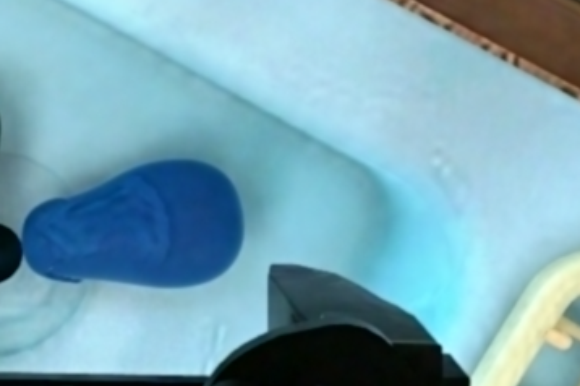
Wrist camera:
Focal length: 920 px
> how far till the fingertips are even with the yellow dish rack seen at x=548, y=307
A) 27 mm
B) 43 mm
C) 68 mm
A
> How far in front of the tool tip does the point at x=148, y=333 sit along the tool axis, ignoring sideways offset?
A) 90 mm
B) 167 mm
A
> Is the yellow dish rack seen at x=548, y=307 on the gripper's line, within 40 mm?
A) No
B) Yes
A
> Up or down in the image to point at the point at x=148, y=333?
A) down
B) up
A
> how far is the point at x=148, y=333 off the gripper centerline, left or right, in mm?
1 mm to the right
